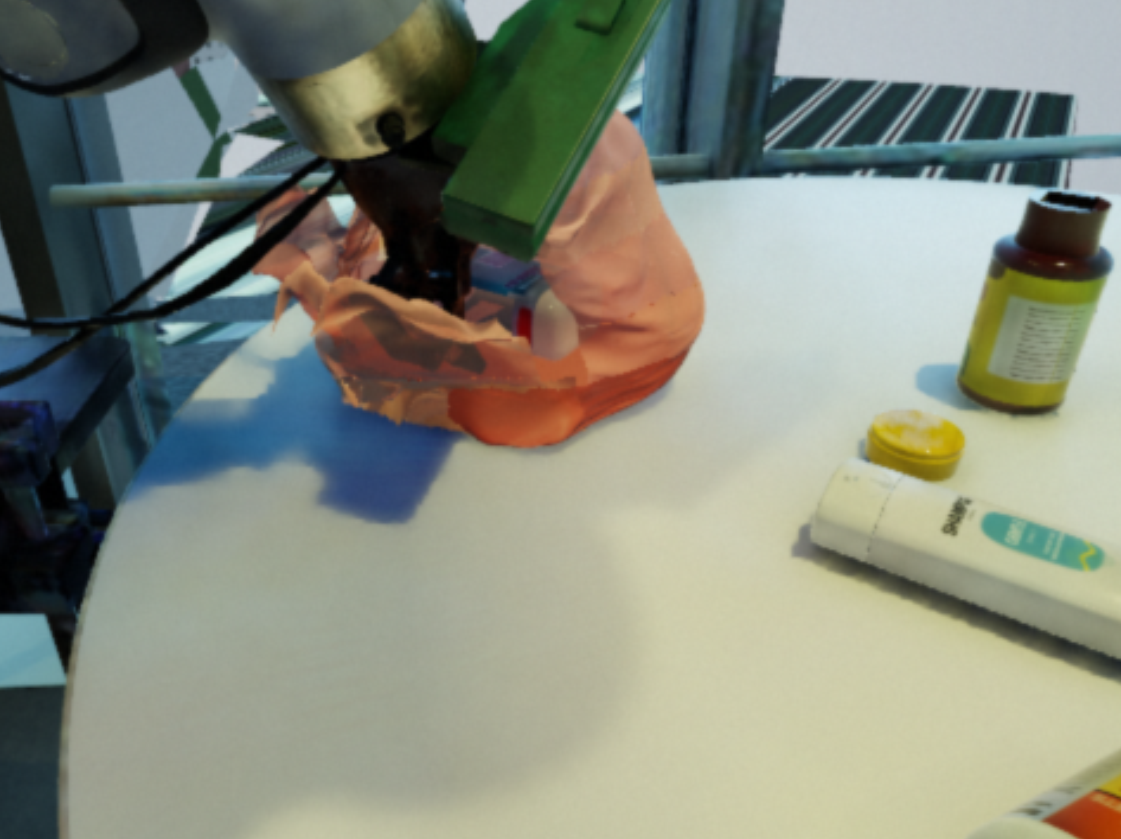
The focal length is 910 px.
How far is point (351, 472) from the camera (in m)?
0.434
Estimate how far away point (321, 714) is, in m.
0.310
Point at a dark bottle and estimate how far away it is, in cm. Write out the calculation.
Pixel: (1020, 349)
Opposite edges: (997, 412), (1077, 192)
Span in pixels = √((1077 − 997)² + (412 − 192)²) = 234 px
True span ≈ 11.0 cm
Depth = focal length × true span / span in pixels = 910 × 11.0 / 234 = 42.8 cm
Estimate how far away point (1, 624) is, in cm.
182.1
